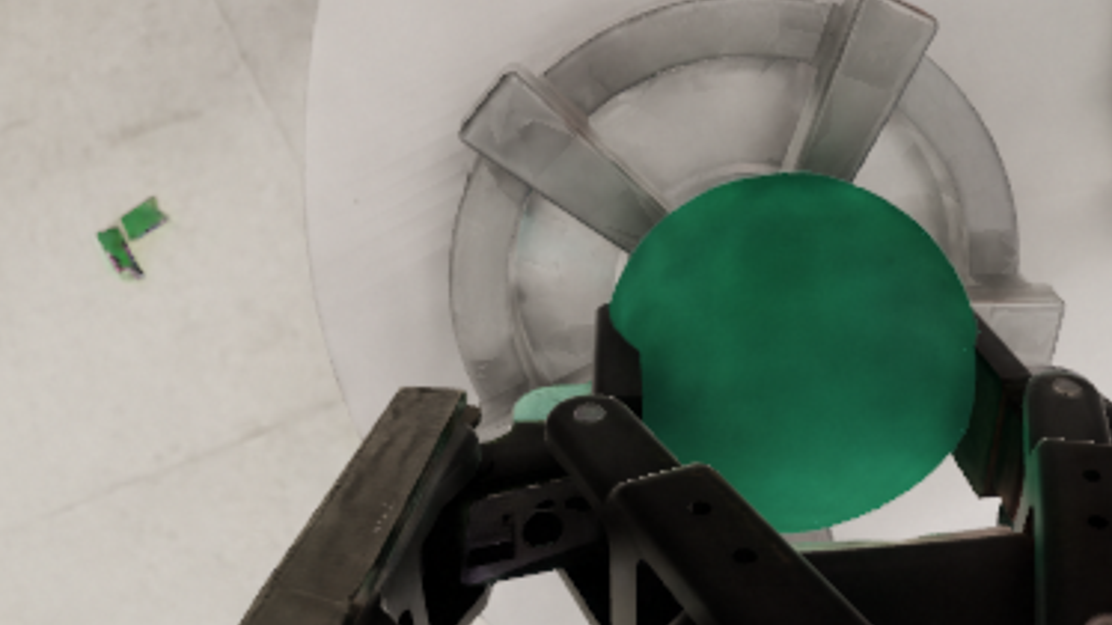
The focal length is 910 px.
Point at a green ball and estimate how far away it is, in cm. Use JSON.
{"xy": [839, 302], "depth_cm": 12.8}
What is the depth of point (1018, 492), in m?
0.12
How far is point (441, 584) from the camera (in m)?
0.12
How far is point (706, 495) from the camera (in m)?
0.09
